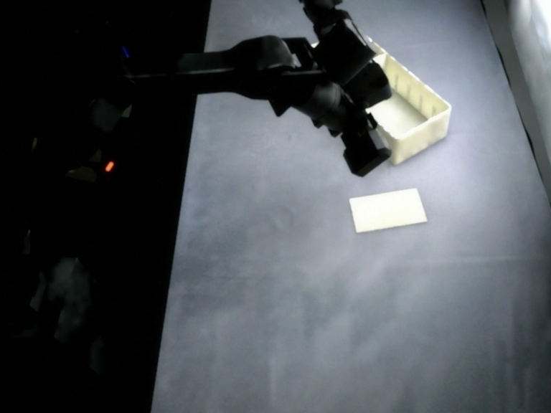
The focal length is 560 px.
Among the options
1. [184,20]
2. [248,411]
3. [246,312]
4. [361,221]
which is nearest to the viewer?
[248,411]

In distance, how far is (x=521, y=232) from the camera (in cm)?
84.7

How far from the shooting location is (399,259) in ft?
2.79

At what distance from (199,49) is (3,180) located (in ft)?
2.24

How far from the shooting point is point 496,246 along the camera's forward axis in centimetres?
84.0

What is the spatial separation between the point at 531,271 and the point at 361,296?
0.827 feet

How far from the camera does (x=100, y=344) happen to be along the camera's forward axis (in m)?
1.01

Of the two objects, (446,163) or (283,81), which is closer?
(283,81)

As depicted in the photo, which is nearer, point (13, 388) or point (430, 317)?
point (430, 317)

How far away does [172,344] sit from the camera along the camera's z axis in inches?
32.26

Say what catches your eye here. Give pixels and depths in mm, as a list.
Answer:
- cream rectangular panel (403,211): 896 mm

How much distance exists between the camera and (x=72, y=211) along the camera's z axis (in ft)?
5.27

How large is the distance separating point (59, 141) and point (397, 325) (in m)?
0.51

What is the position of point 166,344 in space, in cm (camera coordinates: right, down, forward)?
(-16.0, 20.2, 82.1)

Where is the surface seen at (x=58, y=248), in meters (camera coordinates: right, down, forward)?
(-0.610, 0.118, 1.587)

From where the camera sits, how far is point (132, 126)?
1572mm

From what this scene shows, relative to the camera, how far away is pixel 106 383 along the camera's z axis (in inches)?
40.66

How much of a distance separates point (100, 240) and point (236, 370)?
921mm
